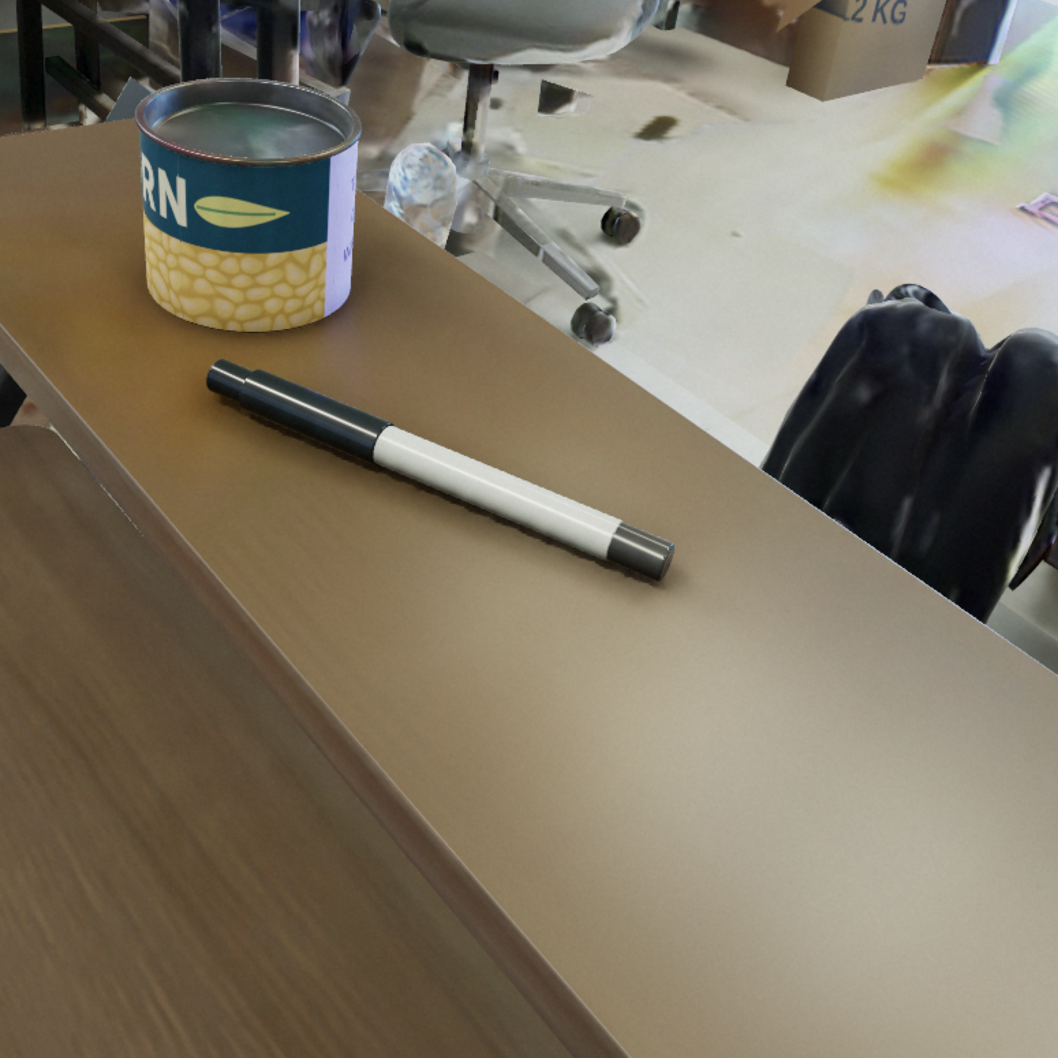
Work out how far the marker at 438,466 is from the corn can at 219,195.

The real-world distance between the marker at 438,466 and the corn can at 219,195 is approximately 103 millimeters.

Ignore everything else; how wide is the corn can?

To fit around the corn can, the fingers should spread 61 millimeters.

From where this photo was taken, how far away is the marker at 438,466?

Relative to the camera, the marker at 438,466 sits at a depth of 303 millimeters.

